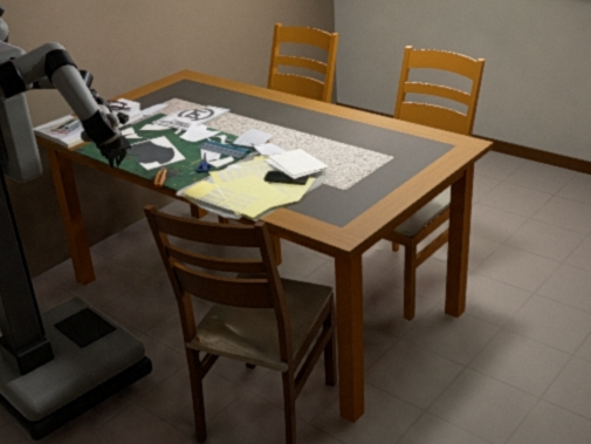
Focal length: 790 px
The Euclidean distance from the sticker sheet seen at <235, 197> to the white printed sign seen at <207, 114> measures 0.8 m.
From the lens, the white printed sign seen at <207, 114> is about 3.2 m away.
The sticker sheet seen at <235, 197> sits 2.5 m from the camera.
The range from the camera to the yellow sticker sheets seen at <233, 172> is 2.7 m.
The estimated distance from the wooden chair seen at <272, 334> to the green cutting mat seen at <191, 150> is 0.8 m.
